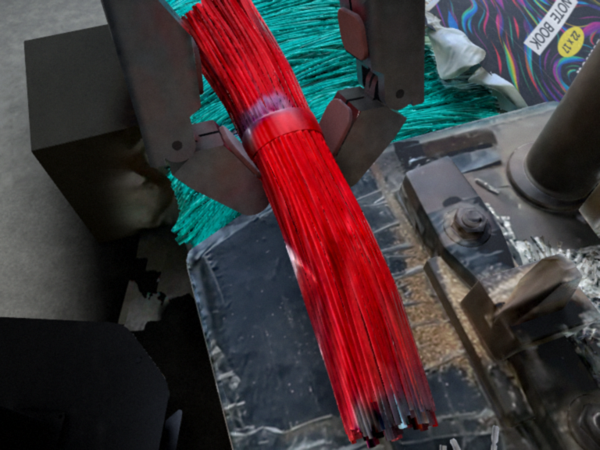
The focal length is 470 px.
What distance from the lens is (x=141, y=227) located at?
52.48 inches

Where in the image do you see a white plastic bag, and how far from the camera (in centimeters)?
[448,59], 37.4 centimeters

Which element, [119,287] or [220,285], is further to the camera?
[119,287]

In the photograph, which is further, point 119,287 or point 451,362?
point 119,287

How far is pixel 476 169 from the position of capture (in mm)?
325

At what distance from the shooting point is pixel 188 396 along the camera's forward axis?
111.6cm

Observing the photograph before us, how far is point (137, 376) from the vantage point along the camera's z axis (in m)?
0.88

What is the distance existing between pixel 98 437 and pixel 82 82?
77.1cm

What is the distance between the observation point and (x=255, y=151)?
249 millimetres

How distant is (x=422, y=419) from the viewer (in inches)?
7.64

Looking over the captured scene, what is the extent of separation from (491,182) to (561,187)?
0.136 ft

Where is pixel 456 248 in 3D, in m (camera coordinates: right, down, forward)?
(0.088, 0.013, 0.267)

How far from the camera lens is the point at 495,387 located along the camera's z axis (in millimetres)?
237

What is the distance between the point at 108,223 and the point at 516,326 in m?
1.22

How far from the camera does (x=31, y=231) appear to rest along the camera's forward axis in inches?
53.39

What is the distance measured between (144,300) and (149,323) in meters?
0.07

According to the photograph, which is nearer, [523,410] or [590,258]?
[523,410]

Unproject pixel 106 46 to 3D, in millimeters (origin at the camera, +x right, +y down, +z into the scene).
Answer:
(-477, -441, 1168)
